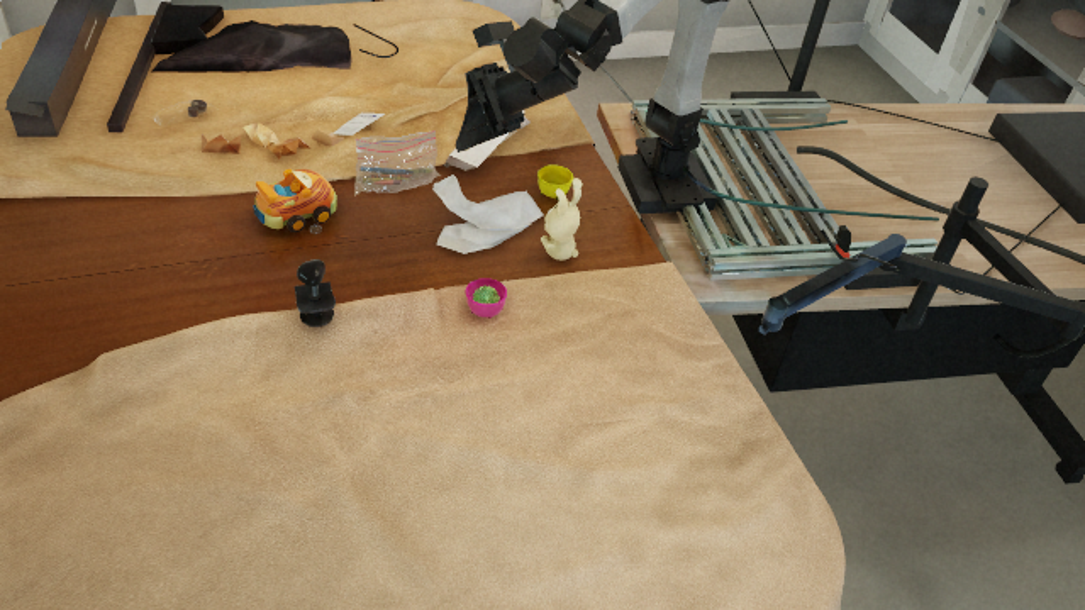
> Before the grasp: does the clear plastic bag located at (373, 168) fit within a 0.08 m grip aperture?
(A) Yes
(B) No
B
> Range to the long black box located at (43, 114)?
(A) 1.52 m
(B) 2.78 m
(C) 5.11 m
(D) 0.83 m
A
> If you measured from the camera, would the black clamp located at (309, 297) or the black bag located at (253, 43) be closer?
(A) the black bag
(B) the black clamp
B
